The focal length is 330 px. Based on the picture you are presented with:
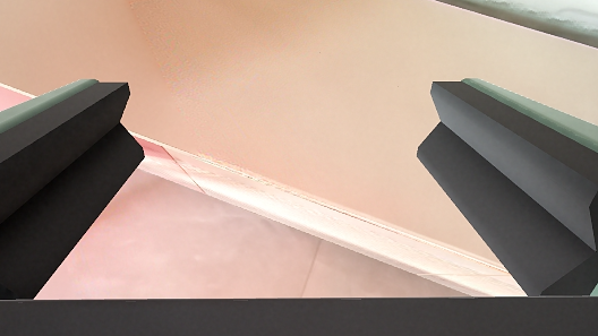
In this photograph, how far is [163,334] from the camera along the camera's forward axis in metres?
0.02

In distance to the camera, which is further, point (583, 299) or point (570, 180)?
point (570, 180)

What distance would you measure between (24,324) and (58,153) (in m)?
0.04

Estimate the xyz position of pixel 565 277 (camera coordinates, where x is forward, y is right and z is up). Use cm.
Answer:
(4.9, 3.8, -1.6)

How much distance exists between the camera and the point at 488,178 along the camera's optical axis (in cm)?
6.8

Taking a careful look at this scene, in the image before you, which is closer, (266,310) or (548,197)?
(266,310)

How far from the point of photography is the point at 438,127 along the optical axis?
8.9 centimetres

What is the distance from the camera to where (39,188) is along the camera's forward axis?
55mm

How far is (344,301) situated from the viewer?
2.4 centimetres

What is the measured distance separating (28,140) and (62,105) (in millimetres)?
18

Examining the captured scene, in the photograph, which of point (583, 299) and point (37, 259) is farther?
point (37, 259)

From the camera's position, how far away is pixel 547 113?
61 mm

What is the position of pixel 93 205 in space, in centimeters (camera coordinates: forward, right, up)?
(6.5, -4.2, -0.8)

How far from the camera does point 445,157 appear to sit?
81 mm

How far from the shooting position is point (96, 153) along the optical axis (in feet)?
0.24

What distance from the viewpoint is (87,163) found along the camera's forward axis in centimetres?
6.8

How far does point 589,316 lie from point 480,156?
2.09 inches

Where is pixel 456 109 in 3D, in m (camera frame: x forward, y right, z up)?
(0.073, 0.034, 0.013)
